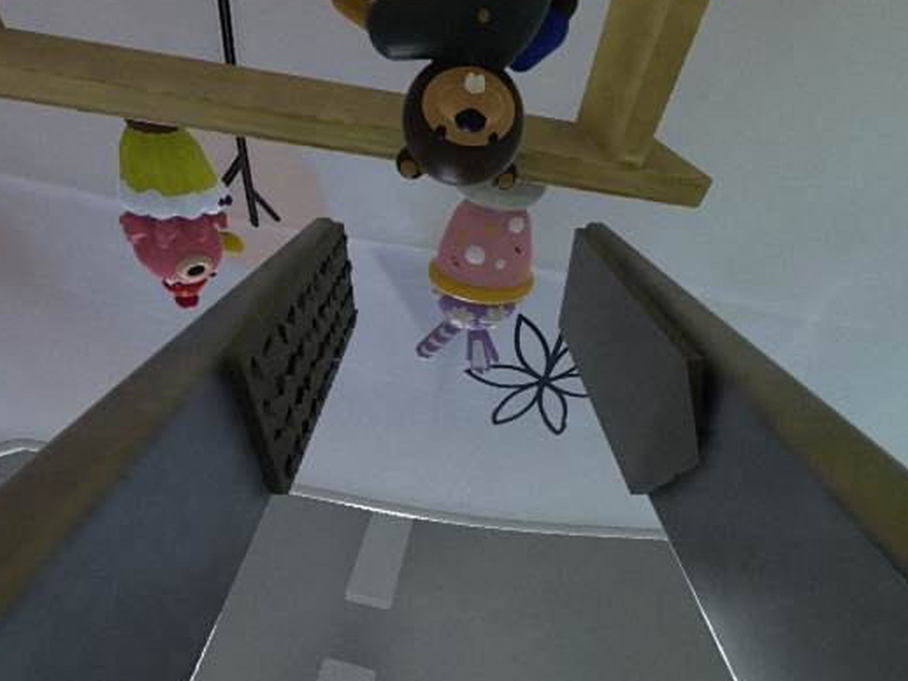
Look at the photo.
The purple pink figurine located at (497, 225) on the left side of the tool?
no

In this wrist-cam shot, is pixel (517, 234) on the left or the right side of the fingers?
right

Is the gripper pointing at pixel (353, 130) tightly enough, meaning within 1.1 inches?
no

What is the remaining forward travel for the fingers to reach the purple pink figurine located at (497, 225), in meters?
0.064

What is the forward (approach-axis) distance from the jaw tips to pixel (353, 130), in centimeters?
4.5

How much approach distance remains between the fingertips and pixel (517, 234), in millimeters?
66

